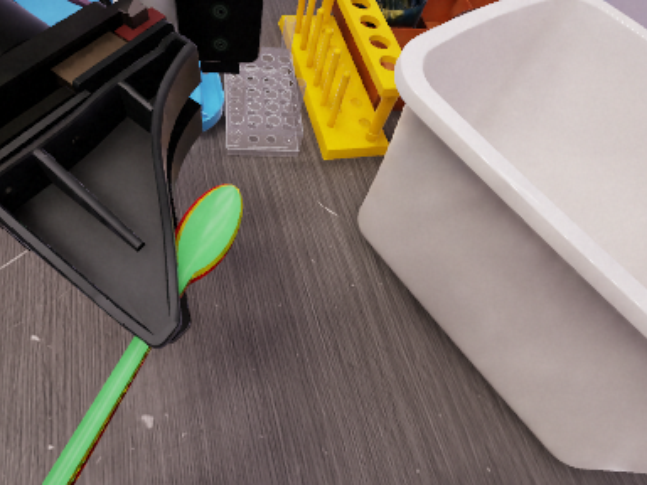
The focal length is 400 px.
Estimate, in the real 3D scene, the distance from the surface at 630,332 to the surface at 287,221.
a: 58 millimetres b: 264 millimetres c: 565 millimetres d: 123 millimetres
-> b
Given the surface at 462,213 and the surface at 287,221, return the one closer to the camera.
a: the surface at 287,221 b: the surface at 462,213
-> b
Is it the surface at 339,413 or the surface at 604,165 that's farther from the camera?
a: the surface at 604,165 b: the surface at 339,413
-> a
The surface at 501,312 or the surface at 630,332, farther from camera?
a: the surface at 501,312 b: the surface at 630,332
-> a
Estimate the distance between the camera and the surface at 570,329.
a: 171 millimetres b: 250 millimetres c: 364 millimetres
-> b
